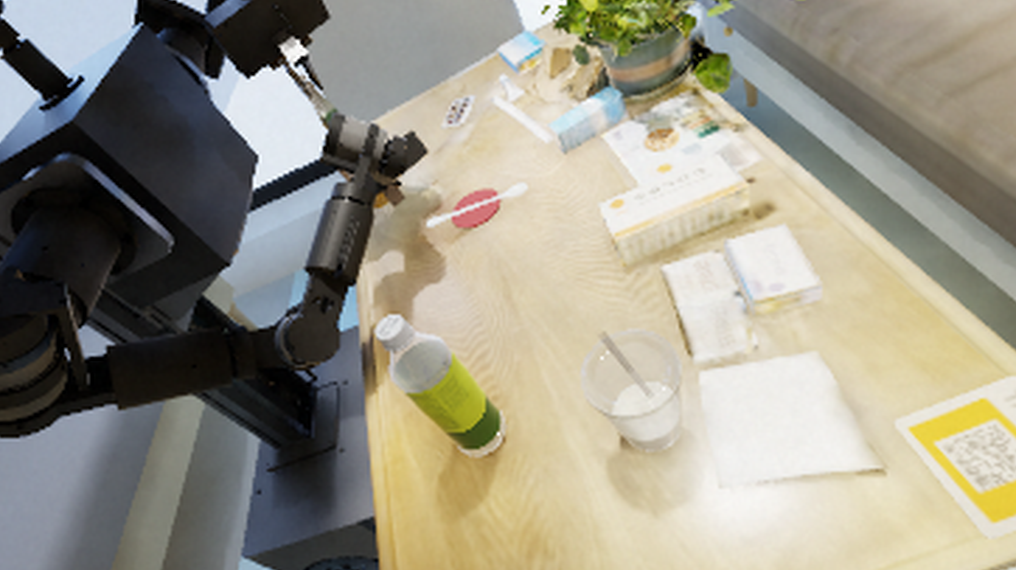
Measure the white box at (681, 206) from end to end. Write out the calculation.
True span: about 16.3 cm
Endpoints: (609, 237), (743, 181)
Apparent span = sqrt((743 - 609)^2 + (237 - 181)^2) = 145 px
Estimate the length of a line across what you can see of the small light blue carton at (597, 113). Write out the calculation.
True span: about 12.2 cm
Endpoints: (555, 140), (622, 98)
Apparent span = sqrt((622 - 555)^2 + (140 - 98)^2) = 79 px
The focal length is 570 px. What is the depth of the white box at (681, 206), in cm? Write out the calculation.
Depth = focal length * true span / apparent span = 570 * 16.3 / 145 = 64.1 cm
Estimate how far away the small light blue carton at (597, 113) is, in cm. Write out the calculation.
Depth = focal length * true span / apparent span = 570 * 12.2 / 79 = 88.0 cm
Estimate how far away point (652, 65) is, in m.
0.87
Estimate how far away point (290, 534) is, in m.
1.19
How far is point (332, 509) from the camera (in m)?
1.19
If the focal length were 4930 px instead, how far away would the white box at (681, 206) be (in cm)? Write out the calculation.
Depth = focal length * true span / apparent span = 4930 * 16.3 / 145 = 554.2 cm
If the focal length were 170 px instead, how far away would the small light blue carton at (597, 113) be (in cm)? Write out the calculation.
Depth = focal length * true span / apparent span = 170 * 12.2 / 79 = 26.3 cm
